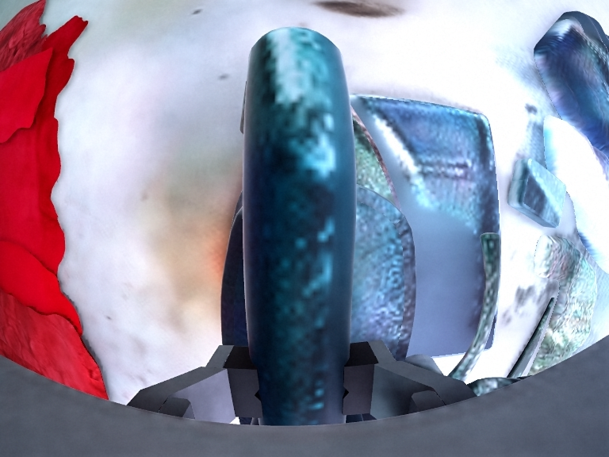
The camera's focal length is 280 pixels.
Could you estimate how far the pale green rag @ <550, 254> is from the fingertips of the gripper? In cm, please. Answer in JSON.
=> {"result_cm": 26.7}
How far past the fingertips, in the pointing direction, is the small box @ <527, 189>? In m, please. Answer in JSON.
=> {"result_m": 0.094}
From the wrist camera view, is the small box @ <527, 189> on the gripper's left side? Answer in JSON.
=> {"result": false}
